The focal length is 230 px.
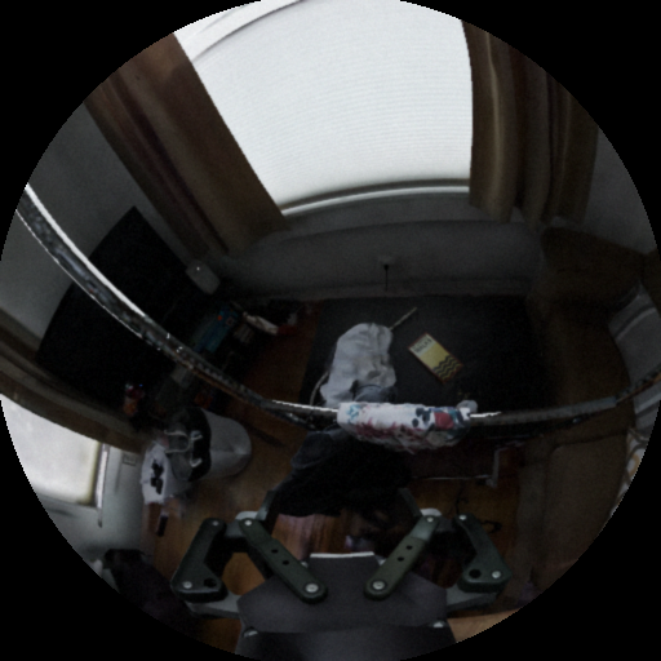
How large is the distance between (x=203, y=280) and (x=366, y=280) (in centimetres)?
98.6

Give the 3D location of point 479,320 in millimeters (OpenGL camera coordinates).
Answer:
(576, 37, -771)

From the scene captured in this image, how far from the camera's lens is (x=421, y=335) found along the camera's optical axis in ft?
2.698

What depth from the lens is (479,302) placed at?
81.0 cm

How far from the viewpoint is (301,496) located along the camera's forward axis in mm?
435

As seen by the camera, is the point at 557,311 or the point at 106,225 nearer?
the point at 557,311

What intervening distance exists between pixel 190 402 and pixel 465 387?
1.452 meters

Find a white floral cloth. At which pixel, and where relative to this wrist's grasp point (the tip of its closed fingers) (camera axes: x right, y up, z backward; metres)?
(431, 433), offset (0.143, -0.027, -0.150)

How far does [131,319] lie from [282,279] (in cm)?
141.2

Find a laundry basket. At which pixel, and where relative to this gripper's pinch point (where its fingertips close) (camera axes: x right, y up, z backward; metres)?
(199, 444), offset (-0.632, -0.422, -0.748)

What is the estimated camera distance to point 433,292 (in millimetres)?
1366

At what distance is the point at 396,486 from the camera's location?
803 millimetres

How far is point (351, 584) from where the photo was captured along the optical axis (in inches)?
2.11

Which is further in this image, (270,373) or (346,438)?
(270,373)

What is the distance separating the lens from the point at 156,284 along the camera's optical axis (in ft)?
3.372

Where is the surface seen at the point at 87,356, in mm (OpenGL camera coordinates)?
(-1277, -139, -732)

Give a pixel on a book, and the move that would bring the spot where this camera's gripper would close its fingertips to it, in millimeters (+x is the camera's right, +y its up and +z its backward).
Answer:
(429,358), offset (333, 29, -597)

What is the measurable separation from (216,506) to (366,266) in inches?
70.36

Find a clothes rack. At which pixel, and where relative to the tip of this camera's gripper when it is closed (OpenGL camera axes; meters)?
(125,311), offset (-0.215, 0.143, -0.026)

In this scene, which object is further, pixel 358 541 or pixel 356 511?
pixel 356 511

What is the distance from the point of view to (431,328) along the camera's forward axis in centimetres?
82.2
